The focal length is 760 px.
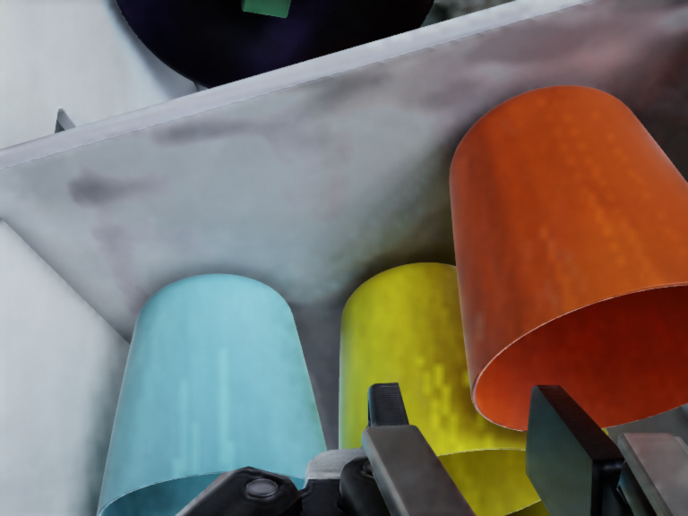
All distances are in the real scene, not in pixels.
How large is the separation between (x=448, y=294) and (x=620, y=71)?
0.095m

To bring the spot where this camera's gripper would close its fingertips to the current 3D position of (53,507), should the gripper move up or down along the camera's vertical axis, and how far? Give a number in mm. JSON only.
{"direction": "down", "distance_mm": 43}

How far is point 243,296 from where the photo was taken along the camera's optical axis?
26.9cm

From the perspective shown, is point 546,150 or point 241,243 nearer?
point 546,150

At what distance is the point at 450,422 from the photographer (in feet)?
0.774

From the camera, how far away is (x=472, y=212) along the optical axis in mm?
210

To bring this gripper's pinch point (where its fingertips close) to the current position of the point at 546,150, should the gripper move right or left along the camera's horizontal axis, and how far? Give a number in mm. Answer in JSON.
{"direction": "right", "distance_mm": 28}

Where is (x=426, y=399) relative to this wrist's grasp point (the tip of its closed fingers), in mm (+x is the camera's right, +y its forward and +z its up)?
(1, 76, -12)

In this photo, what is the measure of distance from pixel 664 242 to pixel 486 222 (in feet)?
0.149

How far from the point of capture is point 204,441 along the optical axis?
22.6 cm

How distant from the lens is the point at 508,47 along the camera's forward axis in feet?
0.697

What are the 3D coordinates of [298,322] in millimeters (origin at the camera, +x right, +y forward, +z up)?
(-19, 316, -27)

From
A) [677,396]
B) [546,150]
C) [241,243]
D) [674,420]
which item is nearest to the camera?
[546,150]

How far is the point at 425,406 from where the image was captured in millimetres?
241

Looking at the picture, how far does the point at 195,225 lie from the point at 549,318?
133 millimetres

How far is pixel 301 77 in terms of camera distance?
215mm

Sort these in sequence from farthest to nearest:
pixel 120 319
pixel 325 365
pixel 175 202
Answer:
pixel 325 365
pixel 120 319
pixel 175 202

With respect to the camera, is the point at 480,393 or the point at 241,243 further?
the point at 241,243

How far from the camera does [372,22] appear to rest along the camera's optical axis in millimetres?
447

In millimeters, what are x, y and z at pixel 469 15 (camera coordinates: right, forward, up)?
(35, 212, 68)

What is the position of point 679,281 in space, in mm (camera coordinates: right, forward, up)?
(73, 166, -5)

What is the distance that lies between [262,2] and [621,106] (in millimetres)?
257

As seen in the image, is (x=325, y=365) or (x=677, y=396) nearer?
(x=677, y=396)

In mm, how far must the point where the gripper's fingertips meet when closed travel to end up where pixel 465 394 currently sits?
78

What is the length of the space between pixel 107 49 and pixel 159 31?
56 mm

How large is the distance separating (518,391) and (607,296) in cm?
7.0

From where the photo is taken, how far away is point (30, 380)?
0.782 ft
